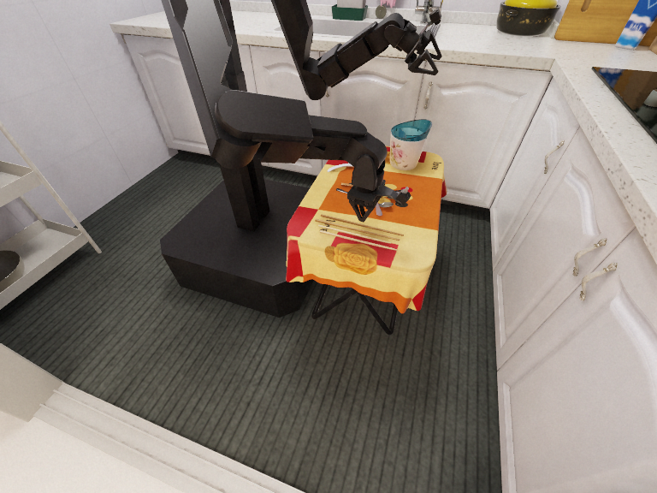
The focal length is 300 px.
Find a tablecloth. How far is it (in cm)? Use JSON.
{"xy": [304, 259], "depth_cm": 85.9}
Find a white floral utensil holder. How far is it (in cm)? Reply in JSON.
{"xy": [409, 150], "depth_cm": 100.2}
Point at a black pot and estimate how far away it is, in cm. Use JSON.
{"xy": [507, 20], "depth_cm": 134.0}
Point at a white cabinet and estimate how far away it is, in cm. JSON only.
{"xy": [510, 211], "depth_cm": 126.7}
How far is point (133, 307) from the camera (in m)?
1.301
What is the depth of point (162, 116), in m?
1.943
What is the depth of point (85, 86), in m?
1.561
